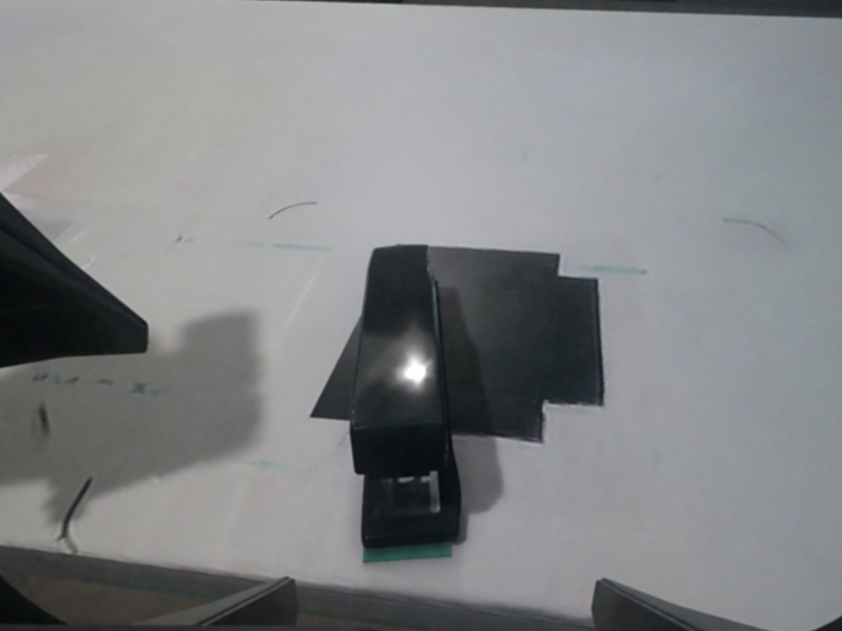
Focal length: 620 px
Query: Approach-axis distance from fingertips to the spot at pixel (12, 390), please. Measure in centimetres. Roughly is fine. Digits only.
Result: 16
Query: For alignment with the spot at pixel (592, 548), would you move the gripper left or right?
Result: right
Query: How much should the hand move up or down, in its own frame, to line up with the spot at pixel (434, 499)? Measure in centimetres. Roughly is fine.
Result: down 5
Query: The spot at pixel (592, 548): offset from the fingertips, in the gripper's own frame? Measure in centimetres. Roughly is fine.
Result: right 6; down 6; forward 7
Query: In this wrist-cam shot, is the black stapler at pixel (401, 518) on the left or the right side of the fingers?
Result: left
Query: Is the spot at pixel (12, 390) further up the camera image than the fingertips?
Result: yes
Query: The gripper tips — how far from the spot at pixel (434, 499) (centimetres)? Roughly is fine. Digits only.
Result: 10
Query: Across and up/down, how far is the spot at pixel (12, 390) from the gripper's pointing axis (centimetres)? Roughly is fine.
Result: left 22; down 4
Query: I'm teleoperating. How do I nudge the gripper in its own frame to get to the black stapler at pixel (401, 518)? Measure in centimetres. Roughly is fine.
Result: left 2; down 5; forward 8
